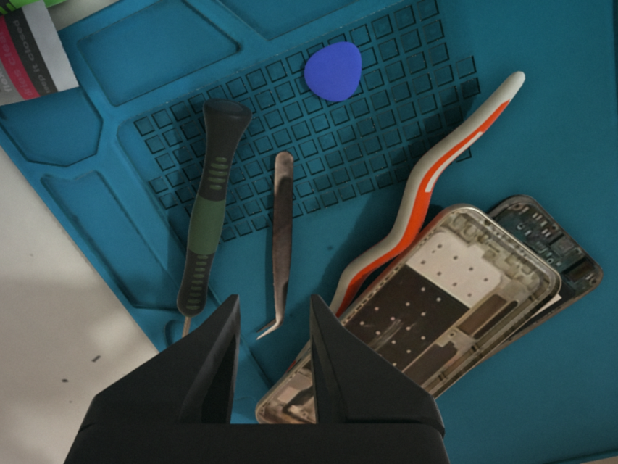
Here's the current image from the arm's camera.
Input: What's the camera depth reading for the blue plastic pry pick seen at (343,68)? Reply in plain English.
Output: It's about 6.4 inches away.
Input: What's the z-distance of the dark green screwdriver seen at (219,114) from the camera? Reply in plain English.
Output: That's 6.1 inches.
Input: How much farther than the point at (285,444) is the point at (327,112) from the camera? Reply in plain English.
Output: Around 3.5 inches deeper.
